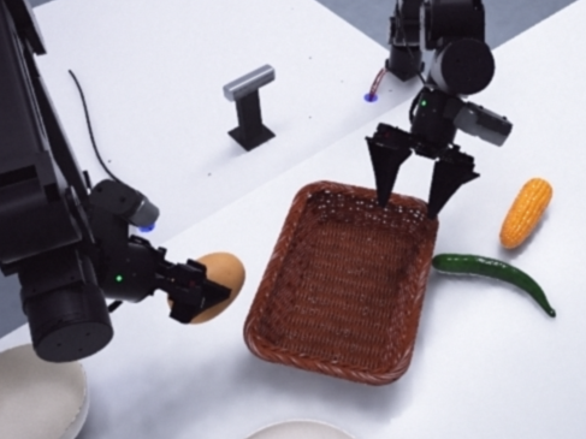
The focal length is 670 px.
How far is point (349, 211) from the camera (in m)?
0.96
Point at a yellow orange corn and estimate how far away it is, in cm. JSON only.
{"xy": [516, 219], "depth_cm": 95.7}
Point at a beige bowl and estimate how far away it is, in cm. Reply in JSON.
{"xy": [15, 413], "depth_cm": 78.8}
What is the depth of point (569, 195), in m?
1.05
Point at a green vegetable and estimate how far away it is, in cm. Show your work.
Location: (447, 264)
Endpoints: (439, 253), (546, 297)
Size in pixels = √((546 - 439)² + (297 - 253)²) = 116 px
True size ≈ 15.5 cm
Distance = focal length · true size / size in pixels = 670 · 15.5 / 116 = 89.5 cm
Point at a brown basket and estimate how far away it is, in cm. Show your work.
Location: (368, 350)
Endpoints: (267, 265), (424, 297)
Size in pixels = √((424 - 267)² + (297 - 265)²) = 160 px
True size ≈ 20.6 cm
Distance = focal length · true size / size in pixels = 670 · 20.6 / 160 = 86.3 cm
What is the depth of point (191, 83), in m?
1.22
